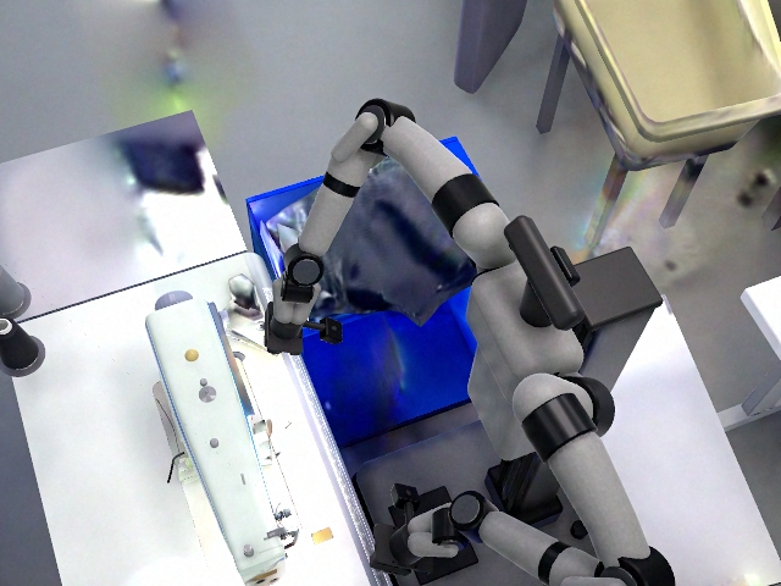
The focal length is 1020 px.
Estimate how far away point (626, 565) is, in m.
1.299
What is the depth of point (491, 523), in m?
1.485
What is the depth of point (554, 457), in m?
1.358
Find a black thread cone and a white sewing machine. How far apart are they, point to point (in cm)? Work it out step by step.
Black thread cone: pixel (11, 355), depth ≈ 175.3 cm
White sewing machine: pixel (219, 383), depth ≈ 173.3 cm
Difference in the image plane ≈ 36.4 cm
Depth difference = 175.3 - 173.3 = 2.0 cm
Distance = √(difference in the image plane² + depth difference²) = √(36.4² + 2.0²) = 36.5 cm
